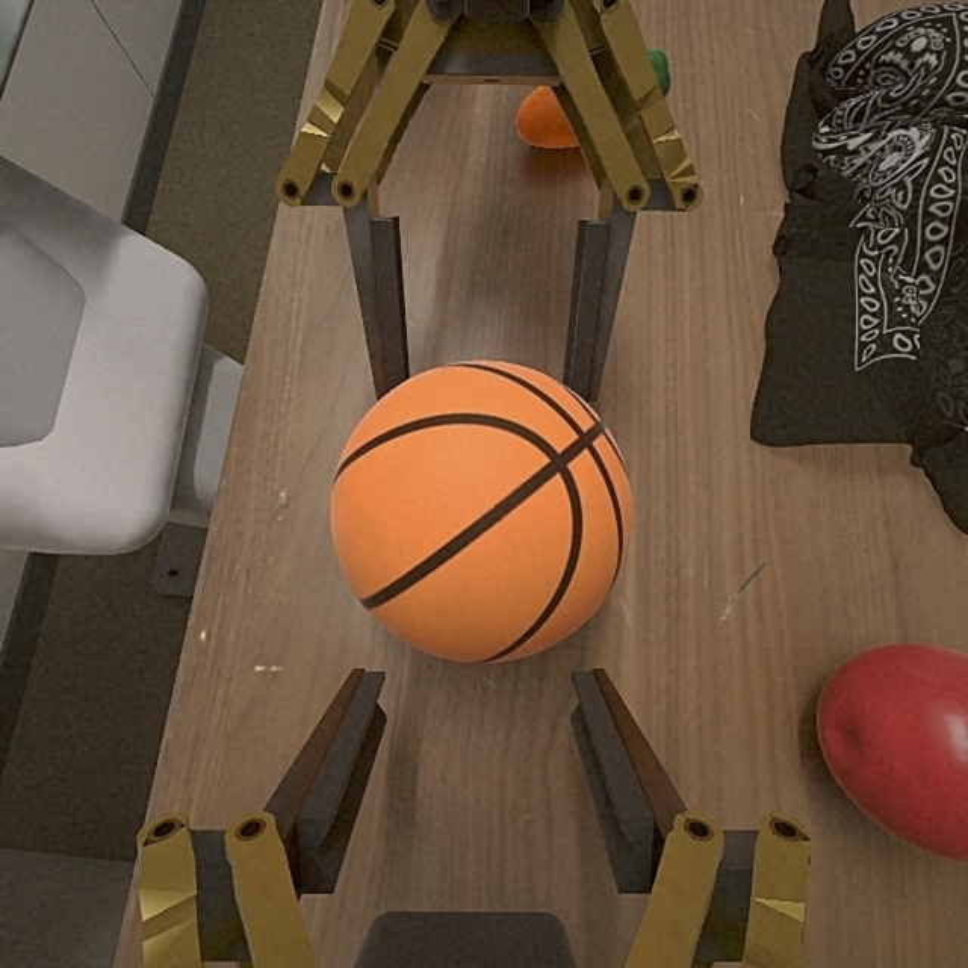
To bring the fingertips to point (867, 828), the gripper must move eighteen centimetres right, nine centimetres down and three centimetres forward.
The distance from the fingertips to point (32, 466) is forty-three centimetres.
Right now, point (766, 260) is twenty-nine centimetres from the gripper tips.
